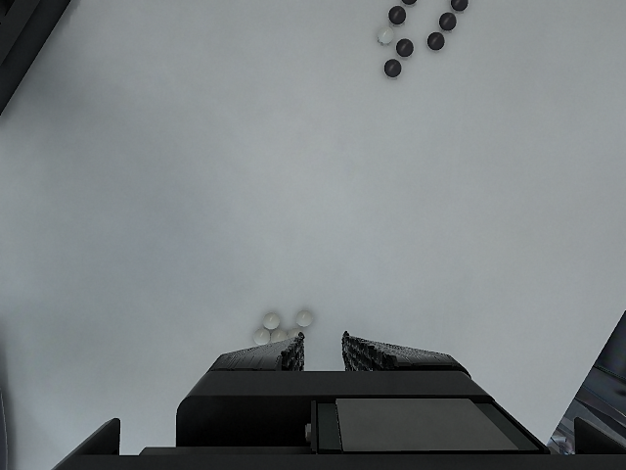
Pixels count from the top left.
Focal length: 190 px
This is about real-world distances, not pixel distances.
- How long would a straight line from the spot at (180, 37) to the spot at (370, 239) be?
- Approximately 27.9 centimetres.
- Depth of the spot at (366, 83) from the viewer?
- Approximately 20.2 centimetres.
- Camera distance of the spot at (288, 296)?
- Approximately 20.2 centimetres.
